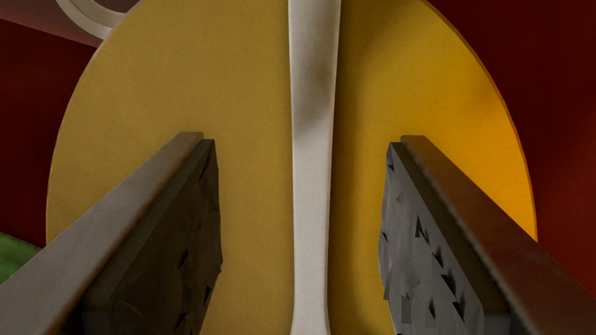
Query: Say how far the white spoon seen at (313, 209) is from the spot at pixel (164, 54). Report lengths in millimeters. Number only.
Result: 48
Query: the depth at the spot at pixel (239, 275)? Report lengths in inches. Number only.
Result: 4.2
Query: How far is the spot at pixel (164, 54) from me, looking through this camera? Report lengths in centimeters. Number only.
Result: 10.3
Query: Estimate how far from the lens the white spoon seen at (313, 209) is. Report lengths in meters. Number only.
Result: 0.098
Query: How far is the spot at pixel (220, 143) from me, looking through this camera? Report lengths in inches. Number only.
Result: 4.1
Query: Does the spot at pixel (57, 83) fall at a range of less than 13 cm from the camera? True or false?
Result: False.
